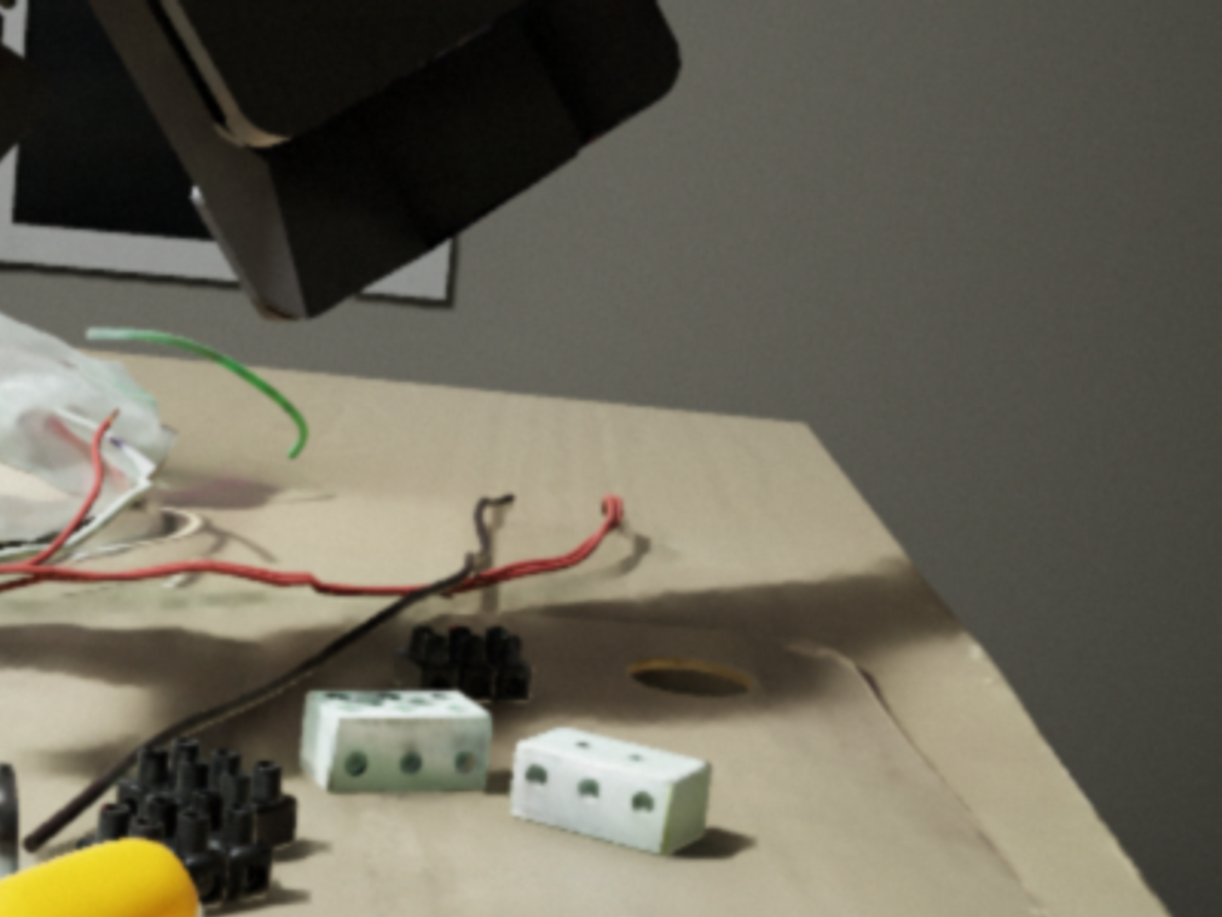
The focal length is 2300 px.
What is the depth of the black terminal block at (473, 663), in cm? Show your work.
True size ≈ 3.5 cm
Endpoints: (394, 661), (528, 666)
Size in pixels = √((528 - 394)² + (666 - 661)²) = 134 px
Depth = focal length × true size / size in pixels = 2300 × 3.5 / 134 = 60.1 cm
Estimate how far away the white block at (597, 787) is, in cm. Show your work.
True size ≈ 4.2 cm
Endpoints: (513, 766), (705, 814)
Size in pixels = √((705 - 513)² + (814 - 766)²) = 198 px
Depth = focal length × true size / size in pixels = 2300 × 4.2 / 198 = 48.8 cm
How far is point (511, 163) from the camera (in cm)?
29.2
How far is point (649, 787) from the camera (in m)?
0.478
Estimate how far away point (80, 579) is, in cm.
65.7
